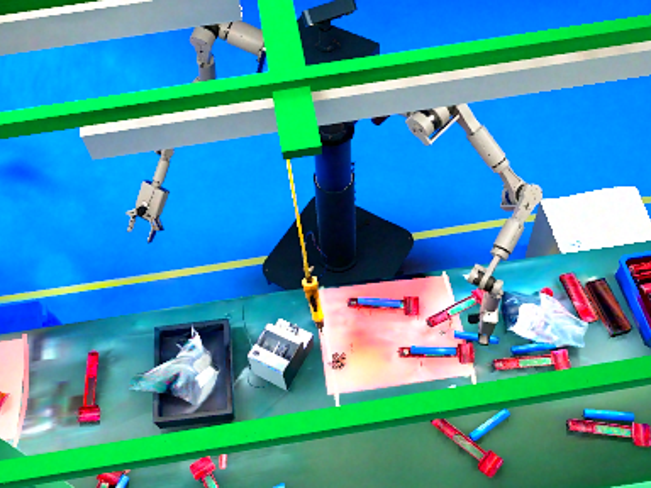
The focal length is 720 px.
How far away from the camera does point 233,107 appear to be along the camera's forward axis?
1132mm

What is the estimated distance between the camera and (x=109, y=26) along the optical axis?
1.308m

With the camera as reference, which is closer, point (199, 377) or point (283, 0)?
point (283, 0)

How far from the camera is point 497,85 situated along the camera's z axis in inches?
46.02

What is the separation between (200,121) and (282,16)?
0.246 meters

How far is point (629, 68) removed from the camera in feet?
3.888

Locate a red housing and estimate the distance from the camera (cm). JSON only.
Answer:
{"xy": [199, 466], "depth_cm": 214.6}

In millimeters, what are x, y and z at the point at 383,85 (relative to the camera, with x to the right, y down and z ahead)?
(93, -252, 1141)

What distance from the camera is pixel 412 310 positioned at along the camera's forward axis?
2374 millimetres

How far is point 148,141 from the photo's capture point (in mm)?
1149

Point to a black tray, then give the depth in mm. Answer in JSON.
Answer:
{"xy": [165, 410], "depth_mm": 2229}

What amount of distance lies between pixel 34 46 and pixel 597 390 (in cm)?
112.0

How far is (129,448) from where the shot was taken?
823 mm

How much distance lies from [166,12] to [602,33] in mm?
751

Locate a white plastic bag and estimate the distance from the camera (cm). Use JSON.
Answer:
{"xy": [567, 327], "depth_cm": 220.7}

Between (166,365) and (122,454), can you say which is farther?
(166,365)

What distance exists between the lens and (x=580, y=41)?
1.142 m

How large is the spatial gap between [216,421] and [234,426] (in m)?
1.442

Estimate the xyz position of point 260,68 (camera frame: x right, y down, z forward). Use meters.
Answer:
(-0.207, -0.555, 2.257)

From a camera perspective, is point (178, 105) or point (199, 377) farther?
point (199, 377)
